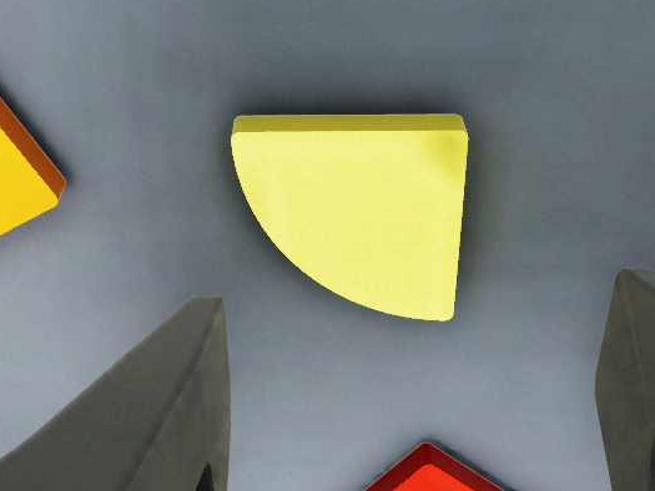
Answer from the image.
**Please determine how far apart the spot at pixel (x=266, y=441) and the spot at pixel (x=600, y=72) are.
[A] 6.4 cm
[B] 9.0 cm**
A

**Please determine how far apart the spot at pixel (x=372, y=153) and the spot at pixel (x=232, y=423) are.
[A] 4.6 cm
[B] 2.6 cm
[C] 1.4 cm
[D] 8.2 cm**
A

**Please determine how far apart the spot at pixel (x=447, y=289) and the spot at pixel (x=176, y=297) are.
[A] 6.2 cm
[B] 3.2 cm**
B

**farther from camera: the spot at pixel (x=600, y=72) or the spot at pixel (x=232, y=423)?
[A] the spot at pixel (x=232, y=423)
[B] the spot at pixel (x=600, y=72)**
A

